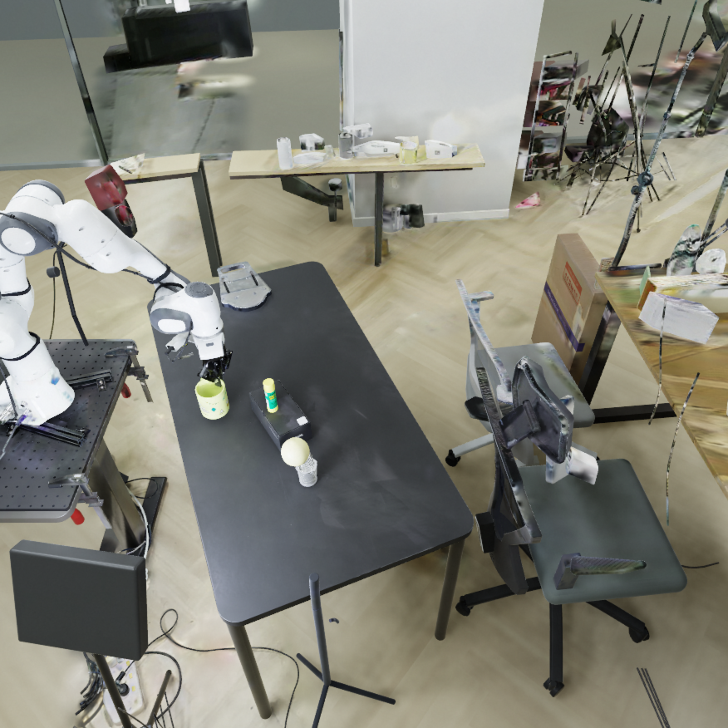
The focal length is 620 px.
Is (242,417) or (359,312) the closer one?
(242,417)

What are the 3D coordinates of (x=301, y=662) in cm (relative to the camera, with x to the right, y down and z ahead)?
(-20.9, 99.6, 211.6)

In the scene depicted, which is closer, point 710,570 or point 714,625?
point 714,625

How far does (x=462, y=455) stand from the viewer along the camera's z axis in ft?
8.886

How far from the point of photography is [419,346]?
319.7 centimetres

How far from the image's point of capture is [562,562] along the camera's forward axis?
1.710 m

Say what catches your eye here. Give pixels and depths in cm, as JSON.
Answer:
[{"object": "spring-mounted yellow ball", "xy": [300, 449], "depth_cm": 160.1}, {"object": "yellow-green cup", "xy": [218, 403], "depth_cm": 183.0}, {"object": "silver metal plate", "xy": [245, 287], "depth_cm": 233.6}]

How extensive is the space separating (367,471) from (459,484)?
3.095 ft

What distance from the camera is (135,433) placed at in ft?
9.217

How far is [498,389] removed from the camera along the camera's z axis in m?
2.093

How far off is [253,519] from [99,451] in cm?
65.7

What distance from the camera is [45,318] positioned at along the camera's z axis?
3.369m

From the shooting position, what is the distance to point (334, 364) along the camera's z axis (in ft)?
6.789

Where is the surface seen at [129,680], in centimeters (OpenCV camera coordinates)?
(-75.4, 101.5, 204.3)

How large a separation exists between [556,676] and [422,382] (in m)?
1.395

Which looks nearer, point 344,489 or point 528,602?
point 344,489

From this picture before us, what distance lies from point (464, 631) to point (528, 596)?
27.3 centimetres

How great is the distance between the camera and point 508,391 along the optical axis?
6.840ft
